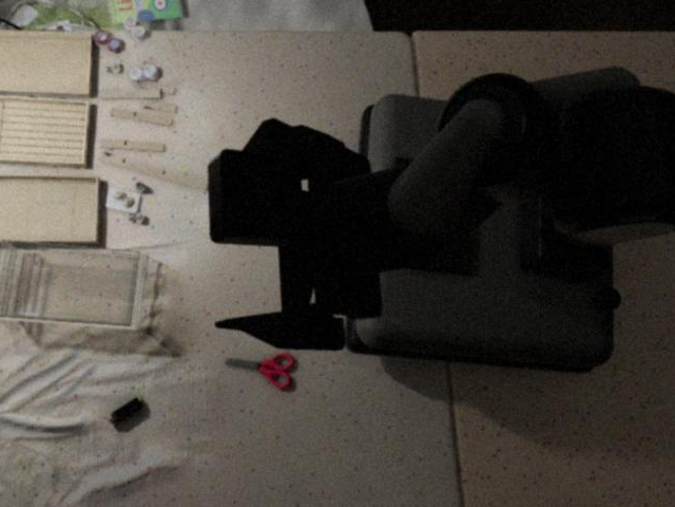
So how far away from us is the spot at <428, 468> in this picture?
1.35 metres
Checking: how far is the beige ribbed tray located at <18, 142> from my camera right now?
1.34 metres
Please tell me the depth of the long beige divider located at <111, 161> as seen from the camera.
1.37 metres
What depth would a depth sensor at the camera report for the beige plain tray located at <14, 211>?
1.32 metres
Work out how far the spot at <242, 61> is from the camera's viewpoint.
1.46 metres
